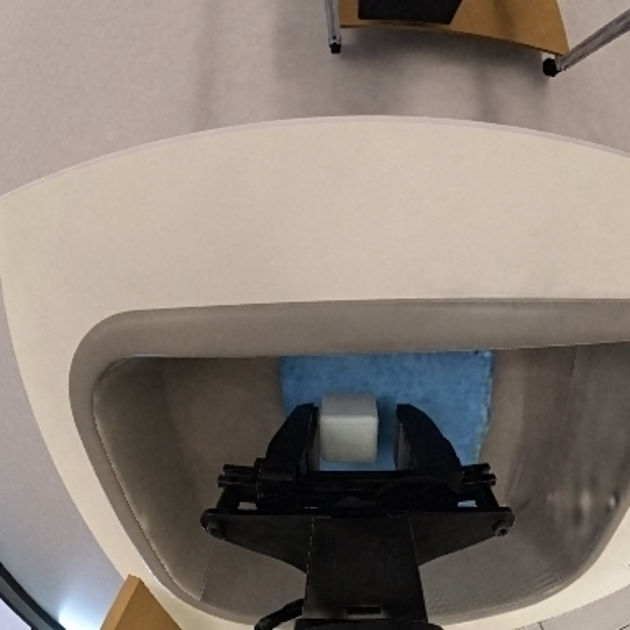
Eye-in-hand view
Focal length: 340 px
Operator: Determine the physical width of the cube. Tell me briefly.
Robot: In reality, the cube is 0.9 inches wide.
